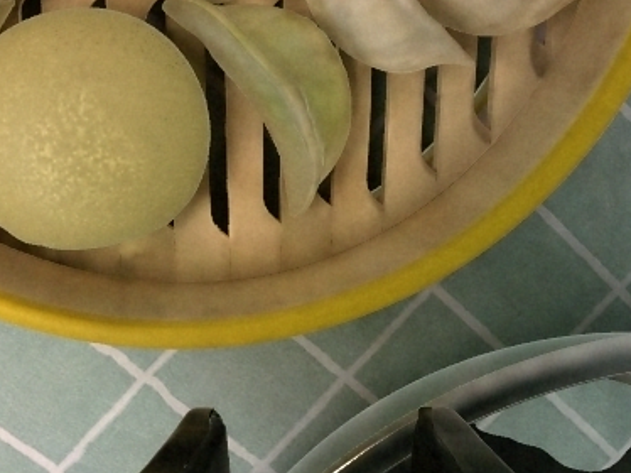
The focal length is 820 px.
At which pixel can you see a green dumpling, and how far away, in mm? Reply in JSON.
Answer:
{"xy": [272, 38], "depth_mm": 181}

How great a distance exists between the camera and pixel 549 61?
0.707 ft

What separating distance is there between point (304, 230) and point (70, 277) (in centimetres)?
6.0

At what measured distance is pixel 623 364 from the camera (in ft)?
0.616

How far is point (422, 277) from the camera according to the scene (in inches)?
7.07

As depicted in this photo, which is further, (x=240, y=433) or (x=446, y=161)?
(x=240, y=433)

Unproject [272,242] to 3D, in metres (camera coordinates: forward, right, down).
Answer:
(0.213, -0.011, 0.002)

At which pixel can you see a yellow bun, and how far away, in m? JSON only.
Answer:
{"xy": [71, 141], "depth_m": 0.158}

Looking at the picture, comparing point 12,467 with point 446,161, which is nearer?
point 446,161

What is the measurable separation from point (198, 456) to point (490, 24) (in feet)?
0.440

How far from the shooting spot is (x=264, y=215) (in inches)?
8.32

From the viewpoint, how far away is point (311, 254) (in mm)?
216

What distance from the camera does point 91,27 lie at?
164 millimetres

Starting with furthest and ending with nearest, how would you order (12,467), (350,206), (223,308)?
1. (12,467)
2. (350,206)
3. (223,308)

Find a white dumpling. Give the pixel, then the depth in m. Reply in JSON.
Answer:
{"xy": [392, 41], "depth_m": 0.188}

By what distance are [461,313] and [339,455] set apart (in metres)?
0.074

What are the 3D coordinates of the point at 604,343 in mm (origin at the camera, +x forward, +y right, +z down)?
(186, 66, 25)

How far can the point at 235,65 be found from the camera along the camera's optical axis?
186 millimetres

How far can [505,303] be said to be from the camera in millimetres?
258

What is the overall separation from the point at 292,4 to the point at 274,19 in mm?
19
